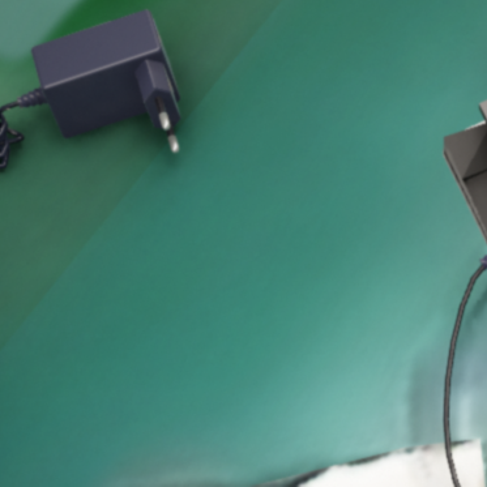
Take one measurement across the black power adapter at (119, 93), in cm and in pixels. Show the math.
True size ≈ 6.0 cm
Edges: (53, 115), (173, 77)
Size in pixels = √((173 − 53)² + (115 − 77)²) = 126 px
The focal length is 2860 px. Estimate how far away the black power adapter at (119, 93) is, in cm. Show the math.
Depth = focal length × true size ÷ size in pixels = 2860 × 6.0 ÷ 126 = 136.2 cm
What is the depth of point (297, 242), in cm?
132.7
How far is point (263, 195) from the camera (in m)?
1.345
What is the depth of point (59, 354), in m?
1.314
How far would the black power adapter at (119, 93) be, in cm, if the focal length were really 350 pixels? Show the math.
Depth = focal length × true size ÷ size in pixels = 350 × 6.0 ÷ 126 = 16.7 cm
